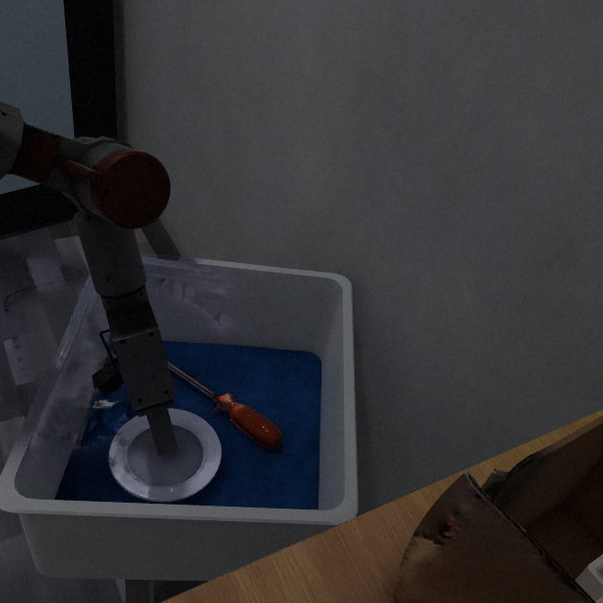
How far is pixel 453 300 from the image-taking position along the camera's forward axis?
2.387 ft

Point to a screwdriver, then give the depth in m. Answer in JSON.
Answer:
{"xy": [267, 432], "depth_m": 0.807}

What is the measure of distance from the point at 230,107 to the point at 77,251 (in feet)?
2.31

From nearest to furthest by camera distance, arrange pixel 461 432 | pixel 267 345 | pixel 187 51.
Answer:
pixel 461 432, pixel 267 345, pixel 187 51

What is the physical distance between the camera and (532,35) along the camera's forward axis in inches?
22.01

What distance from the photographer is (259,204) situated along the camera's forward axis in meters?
1.11

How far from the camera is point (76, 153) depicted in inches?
22.46

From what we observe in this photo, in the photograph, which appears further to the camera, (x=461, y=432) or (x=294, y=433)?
(x=294, y=433)

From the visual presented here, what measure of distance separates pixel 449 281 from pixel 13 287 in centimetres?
113.6

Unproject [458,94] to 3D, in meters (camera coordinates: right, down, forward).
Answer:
(0.155, -0.205, 0.651)

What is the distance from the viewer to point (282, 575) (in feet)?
0.99

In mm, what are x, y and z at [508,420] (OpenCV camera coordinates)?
(219, 125, 692)

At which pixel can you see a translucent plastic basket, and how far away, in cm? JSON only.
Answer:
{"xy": [154, 549], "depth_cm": 65.2}

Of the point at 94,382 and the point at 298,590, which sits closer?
the point at 298,590

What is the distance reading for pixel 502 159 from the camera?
62.0 cm

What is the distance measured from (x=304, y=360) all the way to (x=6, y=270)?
936 mm

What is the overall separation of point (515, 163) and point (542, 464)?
426mm

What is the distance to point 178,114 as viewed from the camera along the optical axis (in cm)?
134.7

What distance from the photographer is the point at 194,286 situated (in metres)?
0.88
